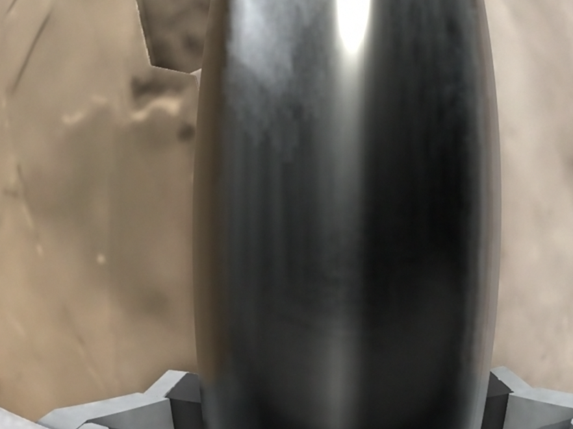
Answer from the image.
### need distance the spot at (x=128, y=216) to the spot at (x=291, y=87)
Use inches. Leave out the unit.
2.9

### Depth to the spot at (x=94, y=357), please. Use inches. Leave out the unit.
3.9

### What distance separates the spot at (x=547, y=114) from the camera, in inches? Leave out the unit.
3.7

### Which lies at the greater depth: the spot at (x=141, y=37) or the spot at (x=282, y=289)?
spot at (x=141, y=37)

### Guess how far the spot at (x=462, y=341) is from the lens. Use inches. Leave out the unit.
1.6

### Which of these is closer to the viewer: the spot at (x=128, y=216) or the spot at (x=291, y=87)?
spot at (x=291, y=87)

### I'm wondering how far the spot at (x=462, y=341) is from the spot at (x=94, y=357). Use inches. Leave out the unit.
4.1

